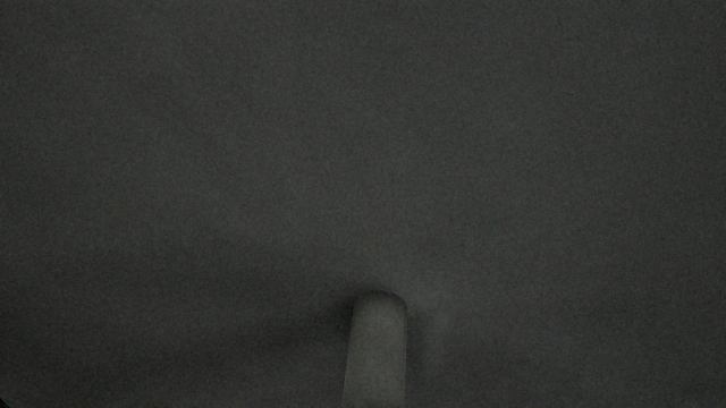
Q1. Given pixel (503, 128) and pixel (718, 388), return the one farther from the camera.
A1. pixel (718, 388)

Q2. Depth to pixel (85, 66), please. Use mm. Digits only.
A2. 53

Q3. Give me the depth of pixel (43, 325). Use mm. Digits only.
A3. 88

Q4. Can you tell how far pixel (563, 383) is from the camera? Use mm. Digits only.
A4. 87

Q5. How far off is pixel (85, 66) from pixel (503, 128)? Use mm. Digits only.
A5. 42

